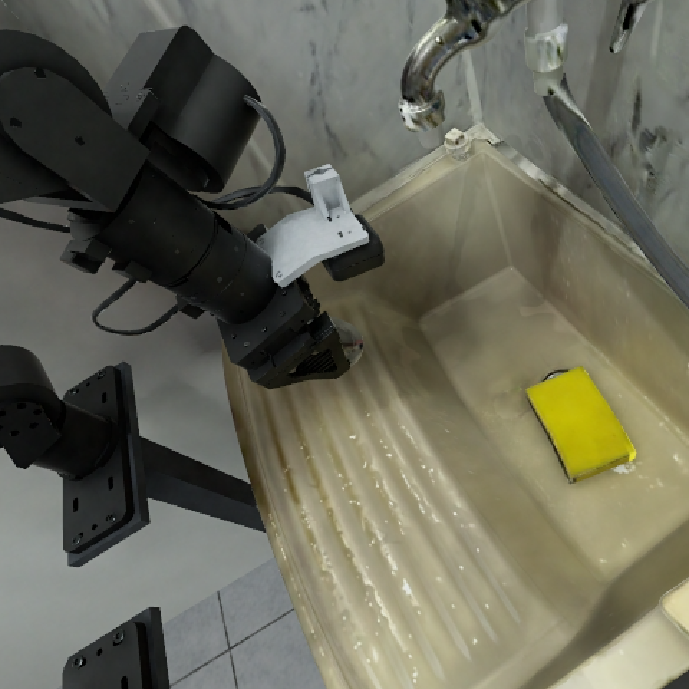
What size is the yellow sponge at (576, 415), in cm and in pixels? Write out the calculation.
Real span ≈ 12.1 cm
Edges: (556, 376), (604, 470)
Apparent span = sqrt((604 - 556)^2 + (470 - 376)^2) = 106 px
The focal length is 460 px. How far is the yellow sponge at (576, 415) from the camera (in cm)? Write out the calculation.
Distance from the camera = focal length * real span / apparent span = 460 * 12.1 / 106 = 52.5 cm
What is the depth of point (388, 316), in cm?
63.4
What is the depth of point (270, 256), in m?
0.320
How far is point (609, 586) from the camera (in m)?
0.441
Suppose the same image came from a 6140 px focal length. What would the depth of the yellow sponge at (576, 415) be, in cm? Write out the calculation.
Distance from the camera = focal length * real span / apparent span = 6140 * 12.1 / 106 = 700.9 cm
